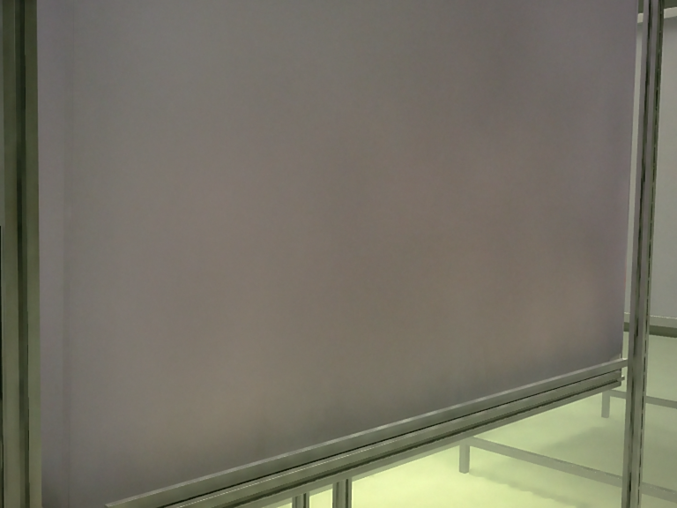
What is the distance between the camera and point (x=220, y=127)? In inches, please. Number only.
31.6
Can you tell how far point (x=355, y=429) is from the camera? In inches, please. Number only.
38.5
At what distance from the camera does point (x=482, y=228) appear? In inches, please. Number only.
46.0
